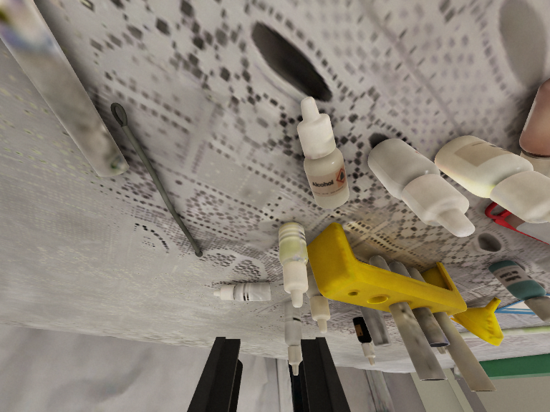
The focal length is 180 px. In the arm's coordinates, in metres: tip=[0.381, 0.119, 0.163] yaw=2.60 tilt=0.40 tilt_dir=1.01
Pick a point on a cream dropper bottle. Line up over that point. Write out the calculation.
Cream dropper bottle: pixel (477, 173)
Where the gripper would land: (273, 221)
Error right in the picture ≈ 0.109 m
Error up in the picture ≈ 0.068 m
Picture right, in the arm's axes = (cos(yaw), sin(yaw)) = (cos(2.60), sin(2.60)) = (-0.857, 0.516)
Picture up, in the arm's axes = (-sin(yaw), cos(yaw)) = (-0.516, -0.857)
Move = error right · picture right + error up · picture up = 0.109 · (-0.857, 0.516) + 0.068 · (-0.516, -0.857) = (-0.129, -0.002) m
New position = tip + move = (0.381, 0.119) + (-0.129, -0.002) = (0.252, 0.117) m
Distance to move = √((-0.129)² + (-0.002)²) = 0.129 m
Lined up before the move (within 0.02 m)? 0.129 ≥ 0.02, so no
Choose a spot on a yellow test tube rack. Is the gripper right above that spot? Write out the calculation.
Yellow test tube rack: pixel (358, 283)
Where the gripper would land: (273, 221)
Error right in the picture ≈ 0.065 m
Error up in the picture ≈ -0.015 m
Picture right, in the arm's axes = (cos(yaw), sin(yaw)) = (cos(2.60), sin(2.60)) = (-0.857, 0.516)
Picture up, in the arm's axes = (-sin(yaw), cos(yaw)) = (-0.516, -0.857)
Move = error right · picture right + error up · picture up = 0.065 · (-0.857, 0.516) + (-0.015) · (-0.516, -0.857) = (-0.048, 0.046) m
New position = tip + move = (0.381, 0.119) + (-0.048, 0.046) = (0.333, 0.165) m
Distance to move = √((-0.048)² + 0.046²) = 0.066 m
Lined up (within 0.02 m)? 0.066 ≥ 0.02, so no
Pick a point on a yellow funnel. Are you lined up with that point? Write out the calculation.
Yellow funnel: pixel (480, 325)
Where the gripper would land: (273, 221)
Error right in the picture ≈ 0.301 m
Error up in the picture ≈ -0.186 m
Picture right, in the arm's axes = (cos(yaw), sin(yaw)) = (cos(2.60), sin(2.60)) = (-0.857, 0.516)
Picture up, in the arm's axes = (-sin(yaw), cos(yaw)) = (-0.516, -0.857)
Move = error right · picture right + error up · picture up = 0.301 · (-0.857, 0.516) + (-0.186) · (-0.516, -0.857) = (-0.162, 0.315) m
New position = tip + move = (0.381, 0.119) + (-0.162, 0.315) = (0.219, 0.434) m
Distance to move = √((-0.162)² + 0.315²) = 0.354 m
Lined up (within 0.02 m)? 0.354 ≥ 0.02, so no
